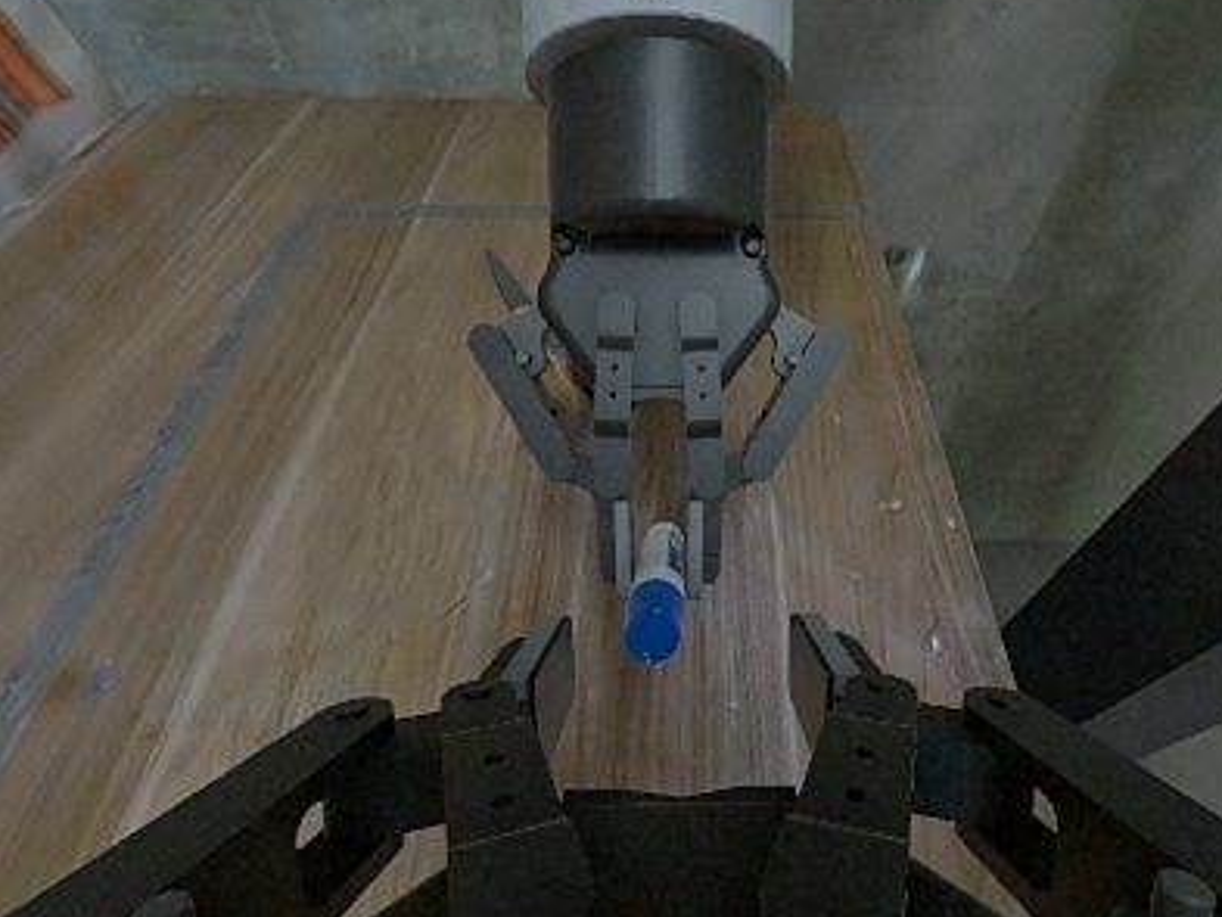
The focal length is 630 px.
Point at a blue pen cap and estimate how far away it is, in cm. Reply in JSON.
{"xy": [657, 638], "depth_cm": 17.6}
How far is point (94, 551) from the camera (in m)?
0.341
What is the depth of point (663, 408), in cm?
40.9
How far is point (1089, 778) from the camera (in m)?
0.082
